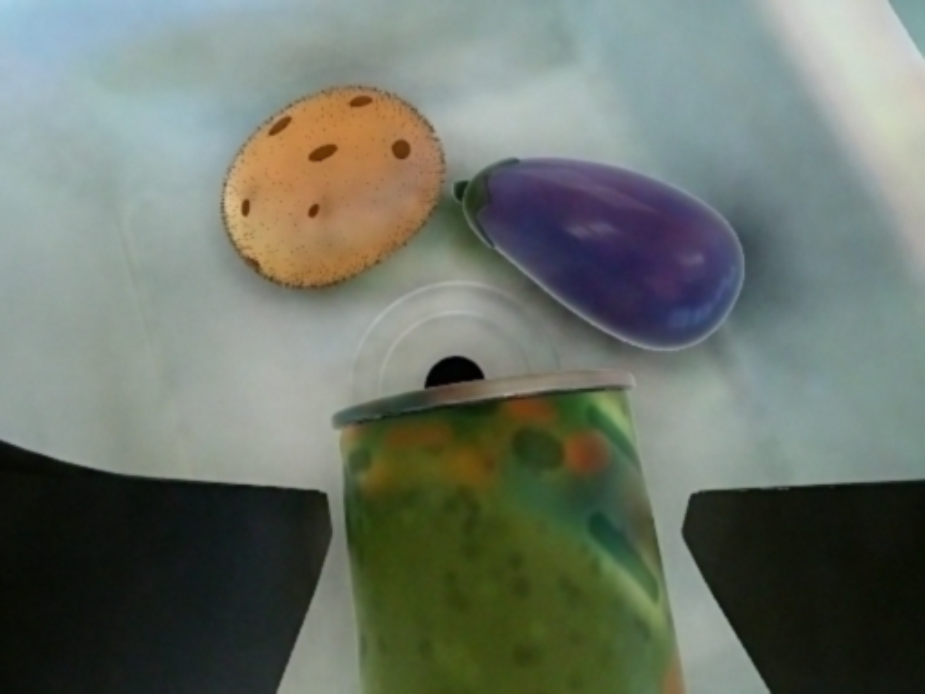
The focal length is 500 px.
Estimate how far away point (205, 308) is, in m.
0.147
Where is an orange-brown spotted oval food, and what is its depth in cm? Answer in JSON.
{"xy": [295, 208], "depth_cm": 11.9}
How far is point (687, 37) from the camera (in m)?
0.124
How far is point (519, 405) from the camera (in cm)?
8.0
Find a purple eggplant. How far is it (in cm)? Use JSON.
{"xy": [640, 234], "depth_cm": 11.1}
